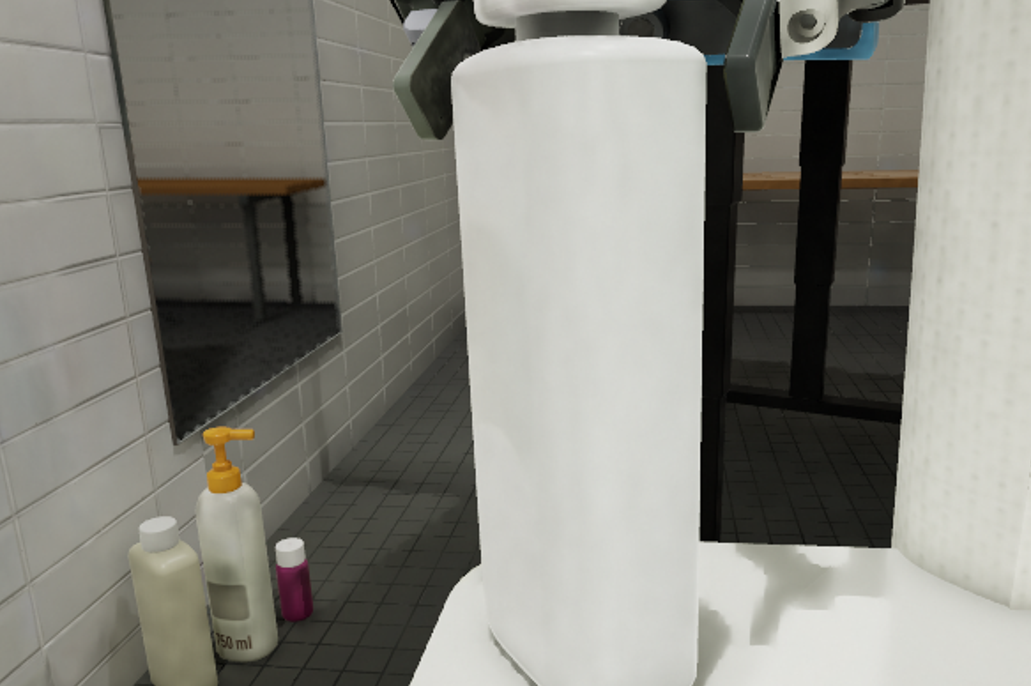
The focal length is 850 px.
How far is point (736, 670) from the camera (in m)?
0.25
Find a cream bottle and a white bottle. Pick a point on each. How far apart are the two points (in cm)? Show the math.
Cream bottle: pixel (188, 646), depth ≈ 97.5 cm
White bottle: pixel (243, 524), depth ≈ 101.9 cm
Difference across the image ≈ 14.1 cm
Depth difference = 101.9 - 97.5 = 4.4 cm
Distance = sqrt(difference across the image^2 + depth difference^2) = sqrt(14.1^2 + 4.4^2) = 14.8 cm
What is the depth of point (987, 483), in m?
0.28
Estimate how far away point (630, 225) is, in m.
0.19
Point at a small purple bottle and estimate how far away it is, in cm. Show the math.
Pixel: (299, 598)
Edge pixels: (288, 539), (298, 620)
Span in the image = sqrt((298 - 288)^2 + (620 - 539)^2) = 82 px
Real span ≈ 11.2 cm
Distance from the camera = focal length * real span / span in the image = 850 * 11.2 / 82 = 116.1 cm
